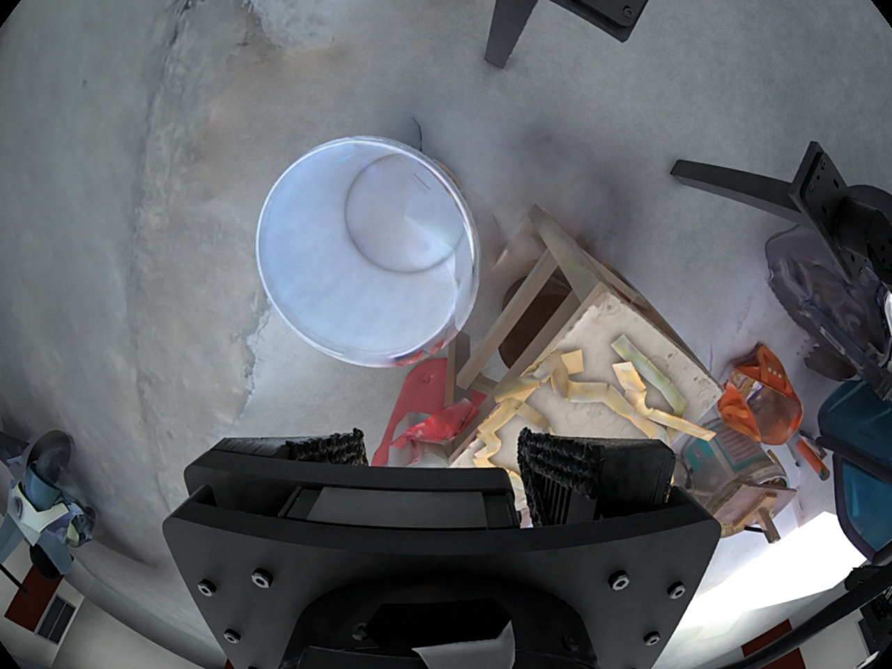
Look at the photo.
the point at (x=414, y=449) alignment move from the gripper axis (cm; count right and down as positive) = (-4.3, 16.6)
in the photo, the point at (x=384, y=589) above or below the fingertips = below
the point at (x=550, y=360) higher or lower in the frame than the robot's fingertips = higher
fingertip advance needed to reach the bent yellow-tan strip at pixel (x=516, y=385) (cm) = 23.6
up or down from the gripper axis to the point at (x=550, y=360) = down
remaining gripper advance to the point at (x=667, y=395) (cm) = 23.9
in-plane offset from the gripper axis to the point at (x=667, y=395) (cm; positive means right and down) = (27.3, 6.3)
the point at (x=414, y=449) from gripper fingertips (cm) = 37.6
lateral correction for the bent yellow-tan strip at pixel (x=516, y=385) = right
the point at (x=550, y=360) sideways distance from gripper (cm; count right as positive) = 11.1
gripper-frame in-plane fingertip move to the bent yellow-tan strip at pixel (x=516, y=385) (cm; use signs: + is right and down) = (7.7, 4.3)
